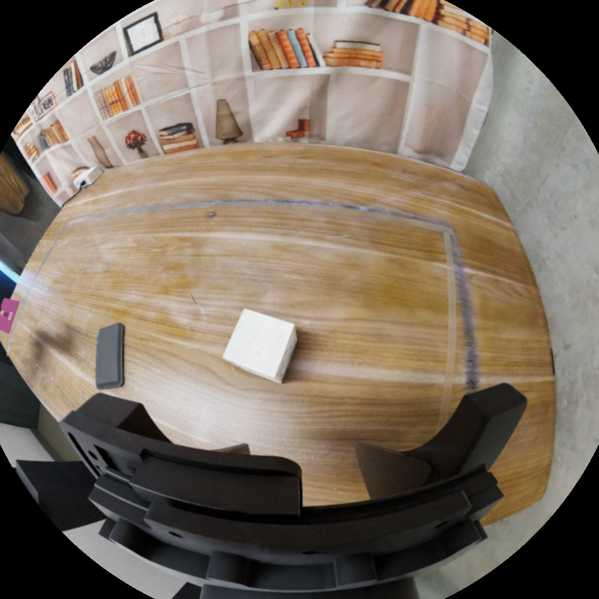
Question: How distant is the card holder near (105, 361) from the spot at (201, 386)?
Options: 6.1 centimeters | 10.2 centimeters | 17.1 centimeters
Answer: 17.1 centimeters

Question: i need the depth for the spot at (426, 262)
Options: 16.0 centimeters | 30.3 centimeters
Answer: 30.3 centimeters

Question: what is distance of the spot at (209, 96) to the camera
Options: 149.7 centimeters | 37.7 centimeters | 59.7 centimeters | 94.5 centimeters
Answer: 37.7 centimeters

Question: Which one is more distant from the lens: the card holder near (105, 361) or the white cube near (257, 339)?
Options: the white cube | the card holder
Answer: the card holder

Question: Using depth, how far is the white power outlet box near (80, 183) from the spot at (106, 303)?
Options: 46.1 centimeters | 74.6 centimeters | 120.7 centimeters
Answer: 74.6 centimeters

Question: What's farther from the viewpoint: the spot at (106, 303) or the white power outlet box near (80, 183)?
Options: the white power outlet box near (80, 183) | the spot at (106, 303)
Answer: the white power outlet box near (80, 183)

